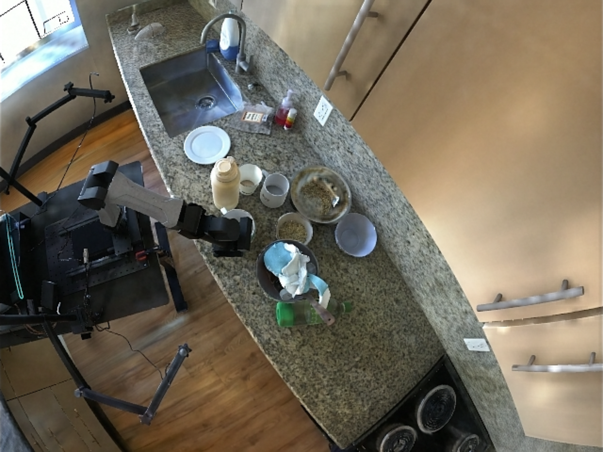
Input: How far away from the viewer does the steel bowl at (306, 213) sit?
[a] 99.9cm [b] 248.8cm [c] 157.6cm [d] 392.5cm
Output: [a] 99.9cm
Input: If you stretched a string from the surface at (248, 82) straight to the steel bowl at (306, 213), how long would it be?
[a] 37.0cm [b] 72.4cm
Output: [b] 72.4cm
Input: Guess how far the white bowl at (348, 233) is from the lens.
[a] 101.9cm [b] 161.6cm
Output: [a] 101.9cm
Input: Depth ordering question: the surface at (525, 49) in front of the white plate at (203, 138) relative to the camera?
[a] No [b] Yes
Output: [b] Yes
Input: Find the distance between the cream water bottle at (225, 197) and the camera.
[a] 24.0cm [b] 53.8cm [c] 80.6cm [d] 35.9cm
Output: [c] 80.6cm
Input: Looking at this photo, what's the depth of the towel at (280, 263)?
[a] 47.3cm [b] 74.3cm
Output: [b] 74.3cm
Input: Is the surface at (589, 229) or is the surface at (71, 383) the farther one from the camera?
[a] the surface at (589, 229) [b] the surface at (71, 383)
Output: [b] the surface at (71, 383)
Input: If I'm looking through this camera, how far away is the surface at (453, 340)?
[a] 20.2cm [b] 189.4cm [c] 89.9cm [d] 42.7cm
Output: [c] 89.9cm
